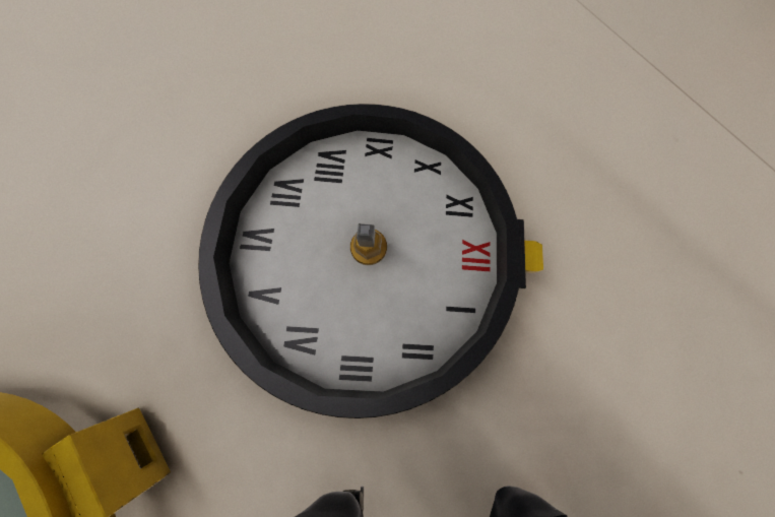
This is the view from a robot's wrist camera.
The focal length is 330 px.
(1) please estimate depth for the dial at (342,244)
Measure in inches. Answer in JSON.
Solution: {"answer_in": 4.3}
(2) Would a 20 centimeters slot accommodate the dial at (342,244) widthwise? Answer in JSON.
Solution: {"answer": true}
